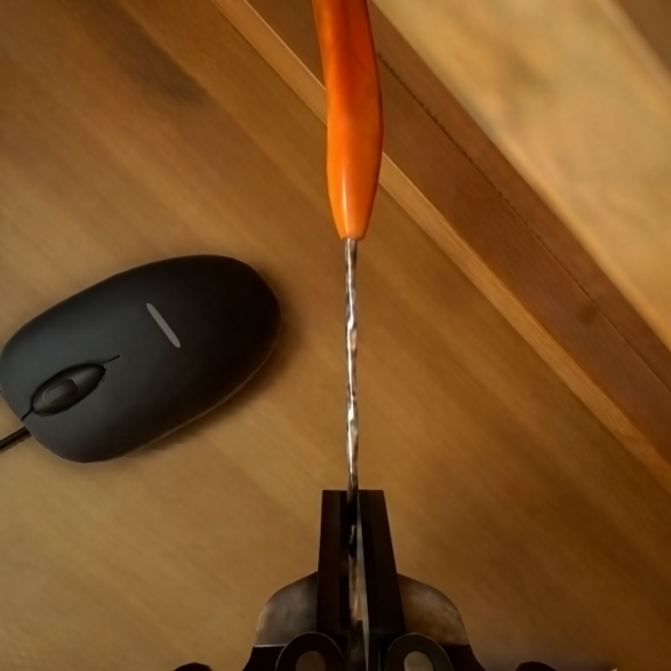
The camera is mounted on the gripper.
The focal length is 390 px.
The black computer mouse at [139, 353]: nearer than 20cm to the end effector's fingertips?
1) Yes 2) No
1) Yes
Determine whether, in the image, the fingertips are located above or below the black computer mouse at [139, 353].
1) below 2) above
1) below
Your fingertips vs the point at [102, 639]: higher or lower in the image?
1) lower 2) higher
2) higher
